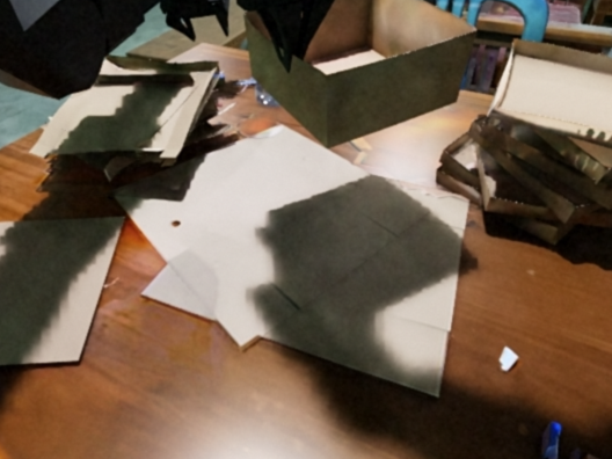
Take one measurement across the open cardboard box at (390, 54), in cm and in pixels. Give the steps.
True size ≈ 19.5 cm
Opposite edges: (262, 86), (476, 34)
Apparent size = √((476 − 262)² + (86 − 34)²) = 220 px
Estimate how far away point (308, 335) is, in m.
0.423
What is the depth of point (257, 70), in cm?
47.2
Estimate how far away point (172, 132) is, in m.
0.598
